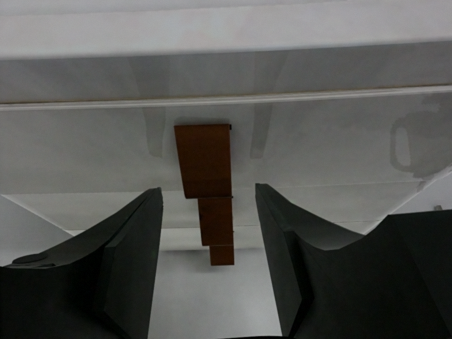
In order to align with point <335, 196>, should the arm translate left or right? Right
What lateral offset separates point <101, 183> from the gripper's fingertips? Round it. 5 cm to the left
Determine the left-right offset of point <94, 156> from the fingertips. Round it. 5 cm to the left
In the approach direction, what's the distance between the fingertips and point <335, 196>? Round it. Roughly 2 cm
